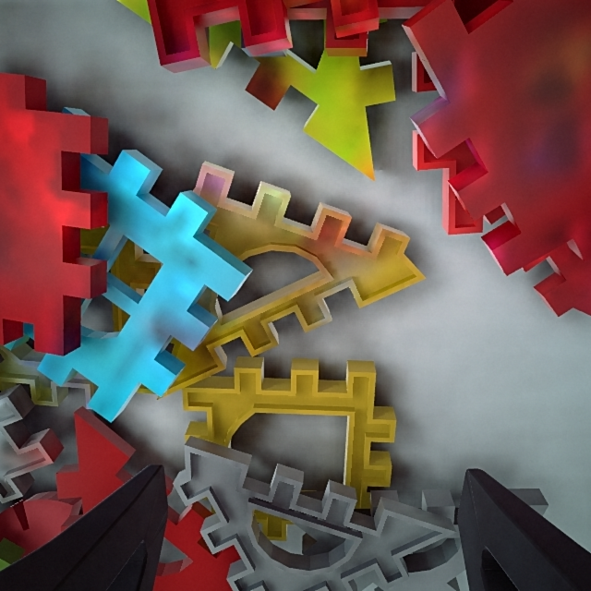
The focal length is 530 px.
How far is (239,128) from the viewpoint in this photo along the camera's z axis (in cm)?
11.2

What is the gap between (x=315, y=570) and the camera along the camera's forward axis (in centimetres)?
12.5

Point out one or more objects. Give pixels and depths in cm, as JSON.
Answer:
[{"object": "yellow triangular tile", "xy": [251, 226], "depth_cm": 11.0}, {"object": "grey tile", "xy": [220, 467], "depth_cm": 12.5}, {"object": "yellow frame tile", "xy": [345, 395], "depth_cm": 12.5}]

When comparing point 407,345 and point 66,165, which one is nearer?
point 66,165

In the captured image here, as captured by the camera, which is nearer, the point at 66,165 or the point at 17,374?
the point at 66,165

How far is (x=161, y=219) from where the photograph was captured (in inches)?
4.00

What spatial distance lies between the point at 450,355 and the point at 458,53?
2.84 inches

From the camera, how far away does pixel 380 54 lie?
0.106m

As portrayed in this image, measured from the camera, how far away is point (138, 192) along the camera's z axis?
0.102m

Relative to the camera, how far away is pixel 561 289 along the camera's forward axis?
0.114 meters

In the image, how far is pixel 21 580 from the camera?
0.222ft

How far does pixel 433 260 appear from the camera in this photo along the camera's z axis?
0.120 meters

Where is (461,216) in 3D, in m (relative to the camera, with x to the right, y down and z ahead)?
(0.031, -0.015, 0.101)

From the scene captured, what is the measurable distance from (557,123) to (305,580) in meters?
0.112

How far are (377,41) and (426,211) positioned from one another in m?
0.036

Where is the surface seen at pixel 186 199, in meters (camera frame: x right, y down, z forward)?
(-0.020, -0.018, 0.100)

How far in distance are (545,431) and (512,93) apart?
0.294 ft

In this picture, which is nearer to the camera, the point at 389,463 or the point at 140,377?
the point at 140,377
